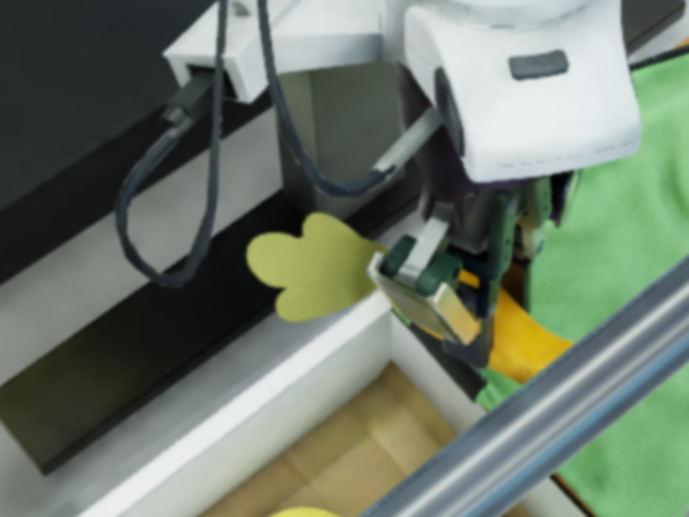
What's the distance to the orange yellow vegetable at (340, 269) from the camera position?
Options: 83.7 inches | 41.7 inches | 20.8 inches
41.7 inches
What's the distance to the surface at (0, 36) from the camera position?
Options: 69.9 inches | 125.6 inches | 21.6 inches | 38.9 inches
69.9 inches
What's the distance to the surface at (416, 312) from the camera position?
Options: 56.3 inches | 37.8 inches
37.8 inches
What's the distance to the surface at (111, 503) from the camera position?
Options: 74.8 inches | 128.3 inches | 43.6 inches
43.6 inches
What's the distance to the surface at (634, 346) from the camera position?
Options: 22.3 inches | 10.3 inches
22.3 inches
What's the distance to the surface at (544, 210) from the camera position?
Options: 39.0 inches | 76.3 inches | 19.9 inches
39.0 inches
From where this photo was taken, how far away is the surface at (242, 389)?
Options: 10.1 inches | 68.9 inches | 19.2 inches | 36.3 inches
68.9 inches
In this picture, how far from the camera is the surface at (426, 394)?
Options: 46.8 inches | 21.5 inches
46.8 inches
